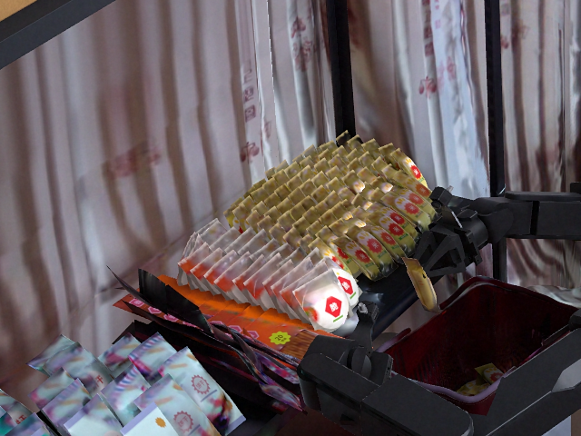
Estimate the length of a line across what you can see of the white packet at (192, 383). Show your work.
Physical span ~ 15.4 cm
Opposite edges: (170, 356), (232, 430)
Span in pixels = sqrt((232 - 170)**2 + (430 - 356)**2) = 97 px
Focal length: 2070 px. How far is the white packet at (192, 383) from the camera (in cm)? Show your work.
Distance = focal length * physical span / span in pixels = 2070 * 15.4 / 97 = 328.6 cm
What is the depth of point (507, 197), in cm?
357.0
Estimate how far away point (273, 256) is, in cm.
365.6
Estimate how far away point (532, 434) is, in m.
2.891
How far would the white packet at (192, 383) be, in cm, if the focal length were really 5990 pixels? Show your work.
Distance = focal length * physical span / span in pixels = 5990 * 15.4 / 97 = 951.0 cm
